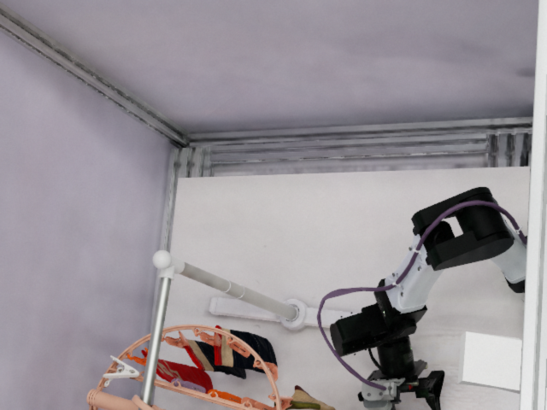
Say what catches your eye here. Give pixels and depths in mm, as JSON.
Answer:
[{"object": "clothes rack", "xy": [167, 264], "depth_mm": 2199}, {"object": "pink clip hanger", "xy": [226, 396], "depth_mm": 2327}]

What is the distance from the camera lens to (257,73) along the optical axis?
2.56 meters

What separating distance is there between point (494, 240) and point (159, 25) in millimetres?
678

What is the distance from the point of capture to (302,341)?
8.678 feet

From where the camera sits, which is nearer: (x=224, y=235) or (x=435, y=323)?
(x=435, y=323)

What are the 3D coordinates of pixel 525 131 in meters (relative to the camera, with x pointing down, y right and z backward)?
(-0.134, 0.456, -2.617)

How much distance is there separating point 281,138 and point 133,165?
0.29 metres

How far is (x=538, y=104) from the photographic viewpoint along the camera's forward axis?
4.912ft

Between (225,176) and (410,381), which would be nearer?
(410,381)

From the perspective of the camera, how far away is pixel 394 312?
228.1 cm

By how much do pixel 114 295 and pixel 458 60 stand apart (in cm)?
78.8

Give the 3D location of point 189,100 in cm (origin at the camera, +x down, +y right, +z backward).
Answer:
(-19.9, -16.0, -274.1)

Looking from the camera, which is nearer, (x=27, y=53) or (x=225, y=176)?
(x=27, y=53)

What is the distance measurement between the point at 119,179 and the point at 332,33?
589 mm

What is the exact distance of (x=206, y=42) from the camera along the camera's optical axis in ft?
8.01

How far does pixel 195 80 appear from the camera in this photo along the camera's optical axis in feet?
8.63

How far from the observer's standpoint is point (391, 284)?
227.8 centimetres

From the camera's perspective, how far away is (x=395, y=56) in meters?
2.43
